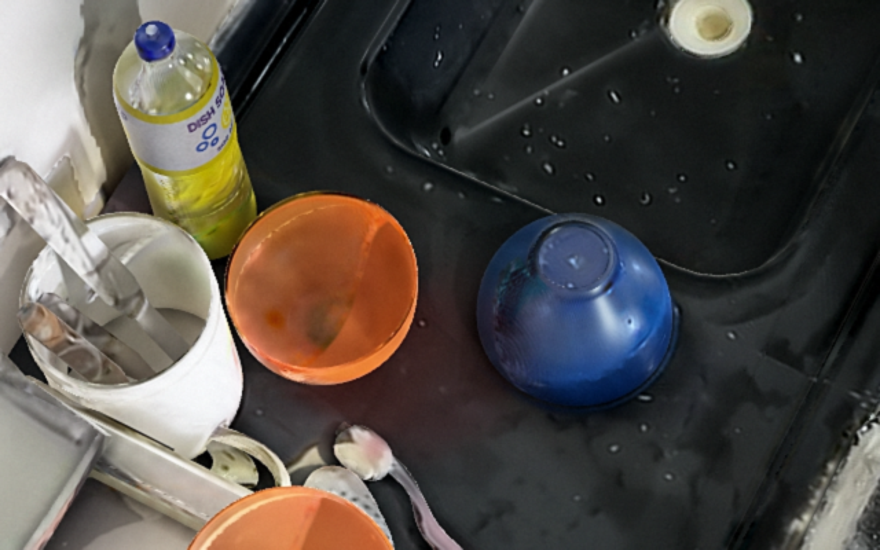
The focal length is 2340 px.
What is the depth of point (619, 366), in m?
1.41
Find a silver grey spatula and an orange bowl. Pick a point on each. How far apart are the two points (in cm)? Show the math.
Silver grey spatula: at (114, 293), depth ≈ 138.1 cm
Orange bowl: at (329, 283), depth ≈ 147.6 cm
Offset across the image ≈ 12.2 cm
Depth offset = 147.6 - 138.1 = 9.5 cm
Distance = √(offset across the image² + depth offset²) = √(12.2² + 9.5²) = 15.5 cm
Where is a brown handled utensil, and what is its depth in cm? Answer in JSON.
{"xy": [87, 355], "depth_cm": 136.3}
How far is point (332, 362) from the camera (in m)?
1.45
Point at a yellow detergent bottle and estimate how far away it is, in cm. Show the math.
Location: (208, 187)
Edges: (133, 156), (235, 122)
Span in pixels = √((235 - 133)² + (156 - 122)²) = 108 px
Physical span ≈ 6.4 cm
Depth = focal length · physical span / span in pixels = 2340 · 6.4 / 108 = 138.7 cm
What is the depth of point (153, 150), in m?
1.37
